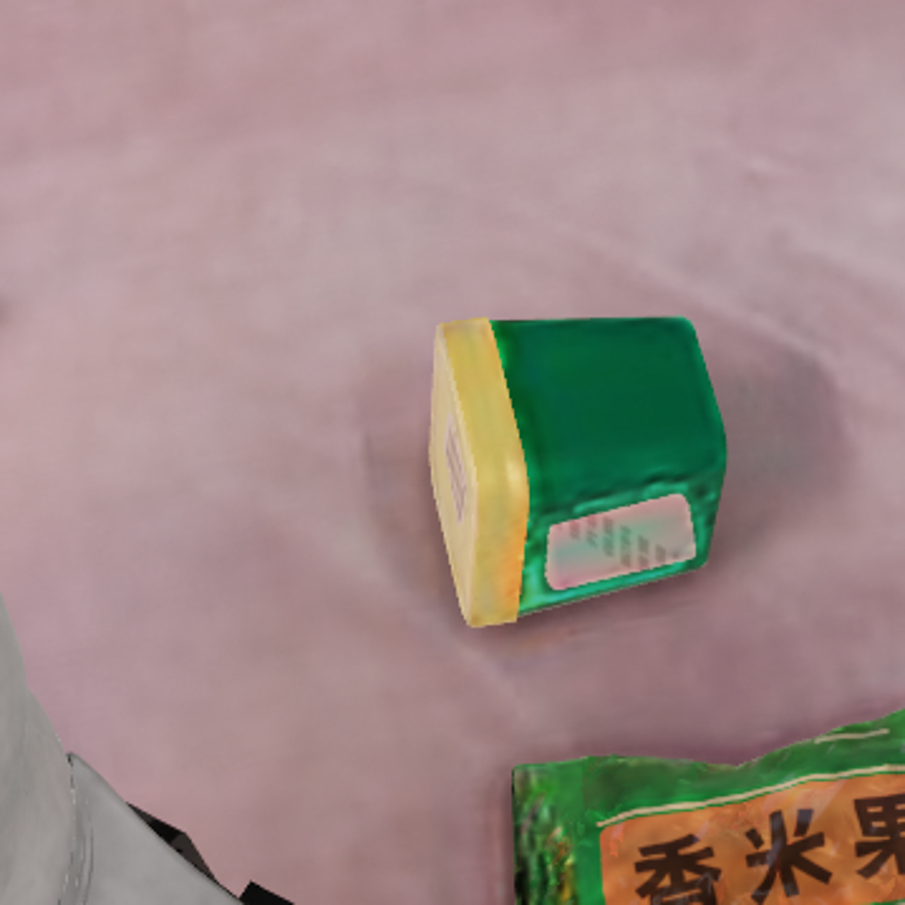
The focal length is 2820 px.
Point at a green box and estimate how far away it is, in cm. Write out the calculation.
Position in the image: (596, 492)
Endpoints: (602, 317), (627, 586)
Span in pixels = sqrt((627 - 602)^2 + (586 - 317)^2) = 270 px
Actual span ≈ 8.5 cm
Distance from the camera = focal length * actual span / span in pixels = 2820 * 8.5 / 270 = 88.8 cm
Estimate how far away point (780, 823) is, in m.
0.794
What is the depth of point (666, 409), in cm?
82.9
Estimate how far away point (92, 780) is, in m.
0.504
